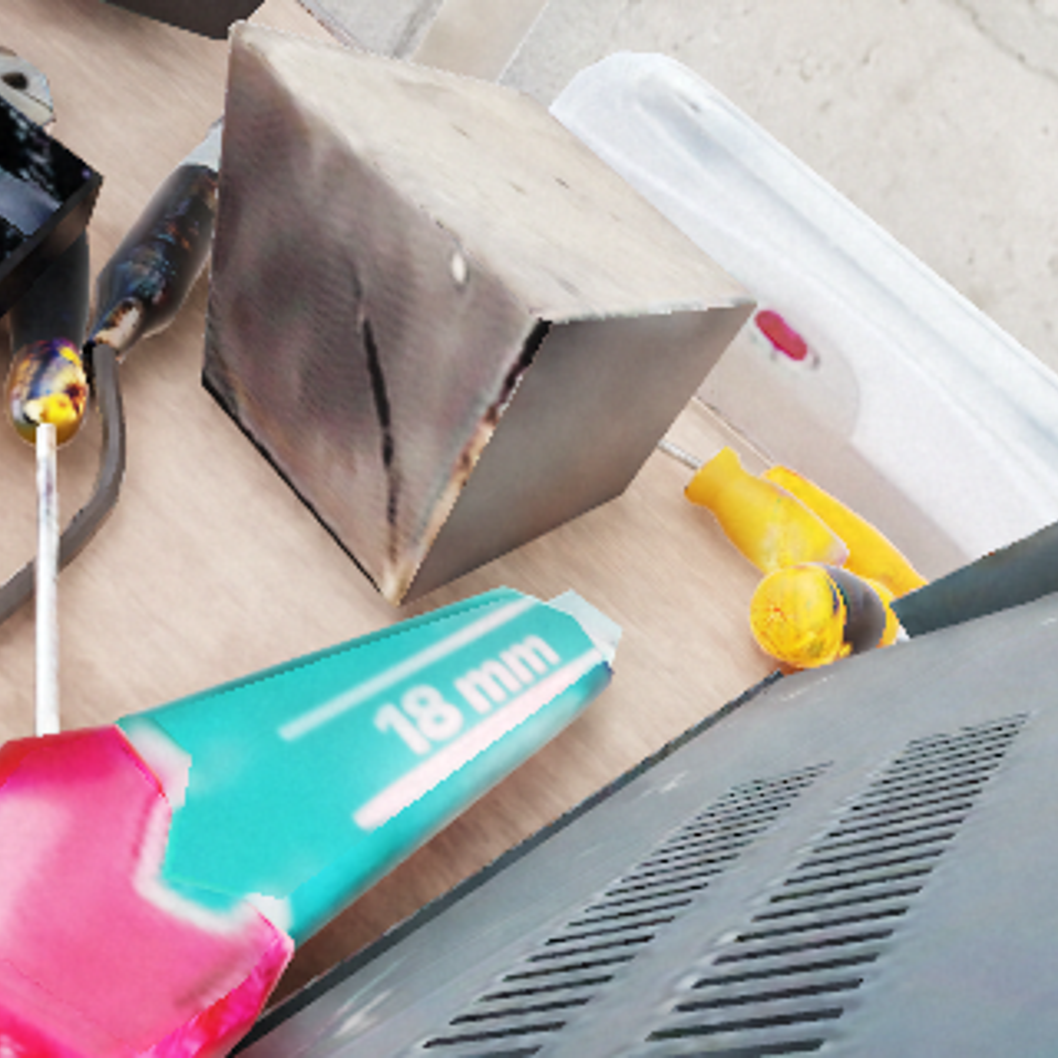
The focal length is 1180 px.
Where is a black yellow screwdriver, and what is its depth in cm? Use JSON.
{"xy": [54, 302], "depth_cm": 21.5}
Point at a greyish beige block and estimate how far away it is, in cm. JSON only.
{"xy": [467, 295], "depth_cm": 20.7}
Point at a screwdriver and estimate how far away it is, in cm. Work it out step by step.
Location: (758, 533)
Edges: (724, 535), (770, 482)
Apparent size = √((770 − 724)² + (535 − 482)²) = 70 px
Physical size ≈ 2.1 cm
Distance = focal length × physical size / apparent size = 1180 × 2.1 / 70 = 35.4 cm
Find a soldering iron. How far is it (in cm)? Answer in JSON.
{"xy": [147, 285], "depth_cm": 23.6}
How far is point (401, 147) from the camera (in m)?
0.221
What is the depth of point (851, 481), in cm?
42.2
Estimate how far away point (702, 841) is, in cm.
16.3
